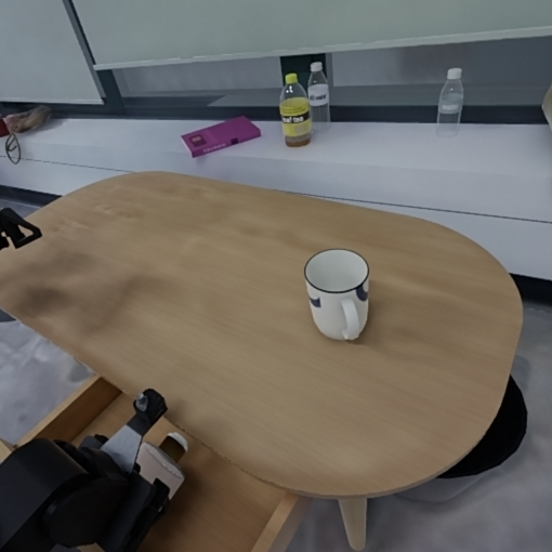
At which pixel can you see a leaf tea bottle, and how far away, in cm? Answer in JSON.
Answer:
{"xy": [294, 132], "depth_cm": 110.5}

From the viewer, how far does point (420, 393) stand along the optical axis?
17.92 inches

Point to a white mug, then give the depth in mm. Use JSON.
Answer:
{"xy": [344, 283], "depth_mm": 542}

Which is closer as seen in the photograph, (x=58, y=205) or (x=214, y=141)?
(x=58, y=205)

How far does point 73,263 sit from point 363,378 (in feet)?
1.953

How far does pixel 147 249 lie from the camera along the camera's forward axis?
74.5 centimetres

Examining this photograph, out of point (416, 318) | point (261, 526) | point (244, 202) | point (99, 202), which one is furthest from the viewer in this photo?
point (99, 202)

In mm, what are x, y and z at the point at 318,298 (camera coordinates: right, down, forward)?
(50, 25, 475)

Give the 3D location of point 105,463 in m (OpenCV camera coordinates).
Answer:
(-0.164, 0.177, 0.371)

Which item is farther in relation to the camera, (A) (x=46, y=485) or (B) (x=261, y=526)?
(B) (x=261, y=526)

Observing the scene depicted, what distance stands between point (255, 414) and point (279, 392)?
0.126 ft

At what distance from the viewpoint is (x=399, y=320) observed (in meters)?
0.535

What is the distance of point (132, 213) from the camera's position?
863 mm

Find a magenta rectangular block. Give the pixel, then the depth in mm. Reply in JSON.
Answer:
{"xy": [225, 135], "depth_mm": 1242}

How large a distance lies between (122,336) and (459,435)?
0.457 metres

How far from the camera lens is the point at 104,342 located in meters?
0.575

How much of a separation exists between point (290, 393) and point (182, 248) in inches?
14.92

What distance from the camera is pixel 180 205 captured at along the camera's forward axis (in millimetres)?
862

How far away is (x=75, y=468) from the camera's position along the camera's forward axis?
0.328m

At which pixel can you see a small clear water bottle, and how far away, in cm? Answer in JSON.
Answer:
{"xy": [454, 112], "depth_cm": 99.7}

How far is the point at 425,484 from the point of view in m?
0.616
